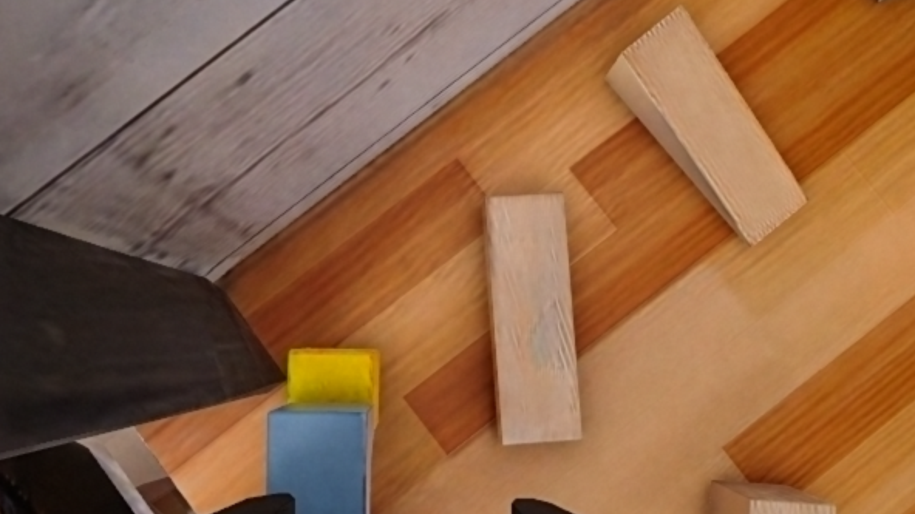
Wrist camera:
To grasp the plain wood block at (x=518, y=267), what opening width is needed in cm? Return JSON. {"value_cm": 3.0}
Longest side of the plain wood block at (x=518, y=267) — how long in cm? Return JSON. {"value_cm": 9.0}
